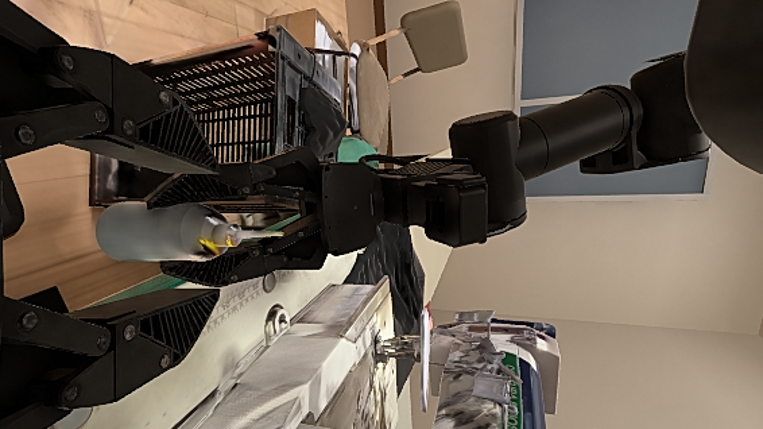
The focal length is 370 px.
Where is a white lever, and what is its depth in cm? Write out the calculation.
Location: (423, 373)
Edges: (425, 307), (425, 412)
Apparent size = 412 − 307 = 105 px
Real size ≈ 9.3 cm
Depth = focal length × real size / apparent size = 370 × 9.3 / 105 = 32.8 cm
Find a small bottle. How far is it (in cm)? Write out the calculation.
Location: (200, 221)
Edges: (190, 202), (190, 260)
Apparent size = 260 − 202 = 58 px
Real size ≈ 3.8 cm
Depth = focal length × real size / apparent size = 370 × 3.8 / 58 = 24.2 cm
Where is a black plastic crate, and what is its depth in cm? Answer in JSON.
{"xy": [283, 107], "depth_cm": 76.1}
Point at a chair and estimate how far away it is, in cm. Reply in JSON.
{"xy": [433, 45], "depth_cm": 153.6}
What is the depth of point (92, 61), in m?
0.102
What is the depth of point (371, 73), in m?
1.568
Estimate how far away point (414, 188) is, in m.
0.296
